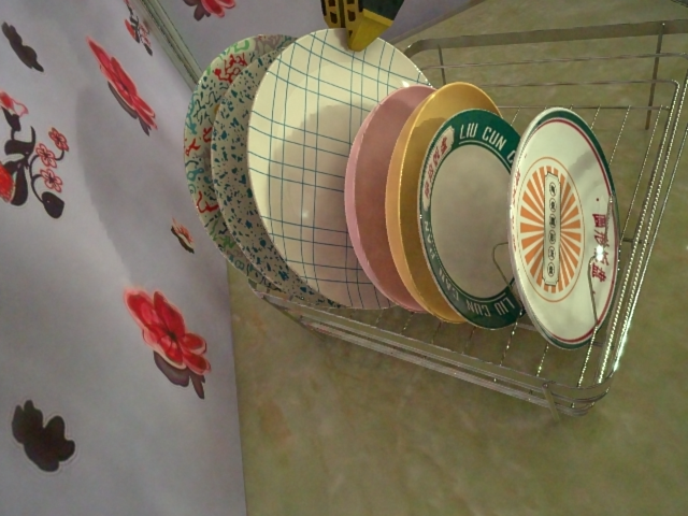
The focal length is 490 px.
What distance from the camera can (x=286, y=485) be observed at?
16.71 inches

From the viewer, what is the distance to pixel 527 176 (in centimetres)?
35.2

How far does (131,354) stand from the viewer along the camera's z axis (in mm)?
370

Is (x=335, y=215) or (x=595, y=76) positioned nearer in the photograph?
(x=335, y=215)

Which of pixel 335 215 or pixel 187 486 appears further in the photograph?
pixel 335 215

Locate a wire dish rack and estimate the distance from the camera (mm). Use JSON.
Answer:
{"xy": [509, 373], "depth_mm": 306}

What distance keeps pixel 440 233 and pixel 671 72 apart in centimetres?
42.6

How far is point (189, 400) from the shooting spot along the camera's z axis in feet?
1.368

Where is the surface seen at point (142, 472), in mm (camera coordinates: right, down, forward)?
(-134, 143, 324)

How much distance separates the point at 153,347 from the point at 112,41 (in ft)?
1.405

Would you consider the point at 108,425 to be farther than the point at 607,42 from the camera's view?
No

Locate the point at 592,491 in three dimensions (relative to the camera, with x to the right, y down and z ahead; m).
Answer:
(0.176, 0.165, 0.343)

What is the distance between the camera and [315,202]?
1.331 ft

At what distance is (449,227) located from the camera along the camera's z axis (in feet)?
1.273

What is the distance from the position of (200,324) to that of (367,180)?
234 millimetres

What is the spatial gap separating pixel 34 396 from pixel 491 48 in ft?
2.438

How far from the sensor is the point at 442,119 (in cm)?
41.1

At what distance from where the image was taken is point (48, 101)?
415 millimetres
